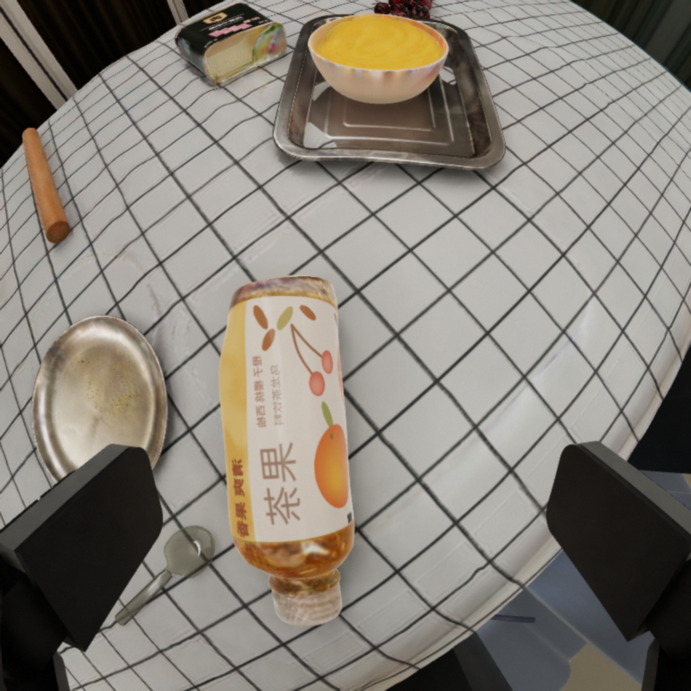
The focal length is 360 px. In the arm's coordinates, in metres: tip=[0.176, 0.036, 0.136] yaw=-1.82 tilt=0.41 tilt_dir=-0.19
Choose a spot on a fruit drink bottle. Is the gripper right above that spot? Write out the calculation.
Fruit drink bottle: pixel (294, 486)
Where the gripper would land: (355, 445)
Offset right in the picture: about -0.026 m
Offset up in the picture: about -0.015 m
Picture right, in the arm's axes = (cos(yaw), sin(yaw)) = (cos(-1.82), sin(-1.82)) = (-0.247, -0.969)
Picture up, in the arm's axes = (-sin(yaw), cos(yaw)) = (0.969, -0.247)
Move = offset right * picture right + offset up * picture up = -0.026 * (-0.247, -0.969) + (-0.015) * (0.969, -0.247) = (-0.008, 0.029) m
New position = tip + move = (0.176, 0.036) + (-0.008, 0.029) = (0.168, 0.065) m
Length of the move = sqrt((-0.008)^2 + 0.029^2) = 0.030 m
Lined up (within 0.02 m)? 0.030 >= 0.02, so no
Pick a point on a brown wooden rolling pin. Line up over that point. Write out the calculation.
Brown wooden rolling pin: pixel (42, 180)
Where the gripper would land: (355, 445)
Offset right in the picture: about -0.312 m
Offset up in the picture: about 0.229 m
Picture right, in the arm's axes = (cos(yaw), sin(yaw)) = (cos(-1.82), sin(-1.82)) = (-0.247, -0.969)
Picture up, in the arm's axes = (-sin(yaw), cos(yaw)) = (0.969, -0.247)
Move = offset right * picture right + offset up * picture up = -0.312 * (-0.247, -0.969) + 0.229 * (0.969, -0.247) = (0.299, 0.246) m
New position = tip + move = (0.176, 0.036) + (0.299, 0.246) = (0.475, 0.282) m
Length of the move = sqrt(0.299^2 + 0.246^2) = 0.387 m
Lined up before moving (within 0.02 m)? 0.387 >= 0.02, so no
